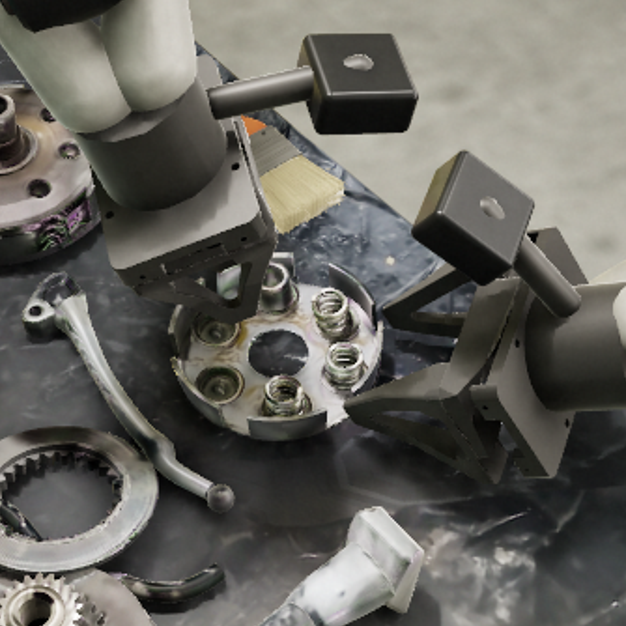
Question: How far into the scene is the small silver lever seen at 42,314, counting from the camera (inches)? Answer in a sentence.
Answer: The camera sees the small silver lever seen at 42,314 at a depth of 31 inches.

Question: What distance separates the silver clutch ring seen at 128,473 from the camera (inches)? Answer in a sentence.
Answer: The picture puts the silver clutch ring seen at 128,473 at a depth of 29 inches.

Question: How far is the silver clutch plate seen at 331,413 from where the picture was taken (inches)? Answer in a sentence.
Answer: The silver clutch plate seen at 331,413 appears at a camera distance of 30 inches.

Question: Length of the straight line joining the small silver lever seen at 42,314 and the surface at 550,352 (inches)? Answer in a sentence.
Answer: The estimated distance from the surface at 550,352 to the small silver lever seen at 42,314 is 11 inches.

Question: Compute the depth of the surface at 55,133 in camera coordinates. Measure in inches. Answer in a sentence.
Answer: The camera is separated from the surface at 55,133 by 33 inches.

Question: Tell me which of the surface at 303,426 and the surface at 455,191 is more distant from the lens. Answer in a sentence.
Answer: Comparing the surface at 455,191 and the surface at 303,426, the more distant object is the surface at 303,426.

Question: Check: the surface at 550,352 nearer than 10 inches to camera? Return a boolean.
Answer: False

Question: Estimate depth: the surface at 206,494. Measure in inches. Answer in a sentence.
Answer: The surface at 206,494 lies at roughly 29 inches from the camera.

